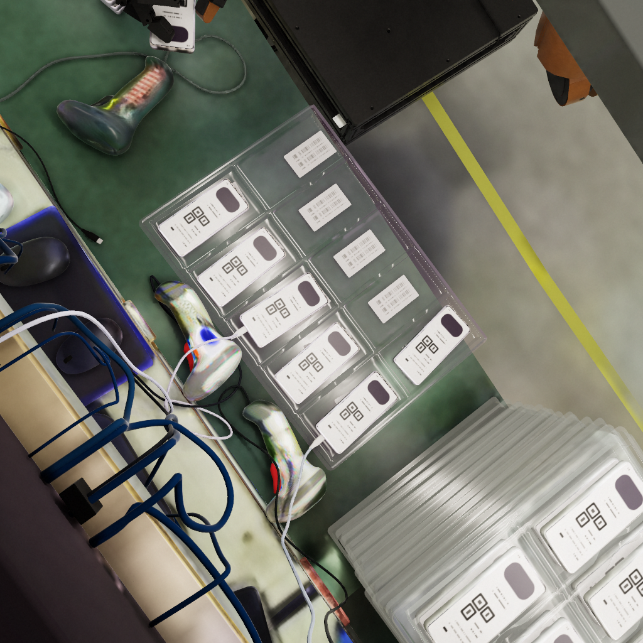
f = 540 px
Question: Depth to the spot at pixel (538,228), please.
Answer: 1808 mm

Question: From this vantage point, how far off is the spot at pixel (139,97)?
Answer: 841 mm

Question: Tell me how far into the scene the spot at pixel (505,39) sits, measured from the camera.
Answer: 1477 mm

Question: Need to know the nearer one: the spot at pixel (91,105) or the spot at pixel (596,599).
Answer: the spot at pixel (596,599)

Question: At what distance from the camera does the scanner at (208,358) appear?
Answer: 802 mm

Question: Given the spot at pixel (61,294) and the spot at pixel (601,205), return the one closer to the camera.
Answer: the spot at pixel (61,294)

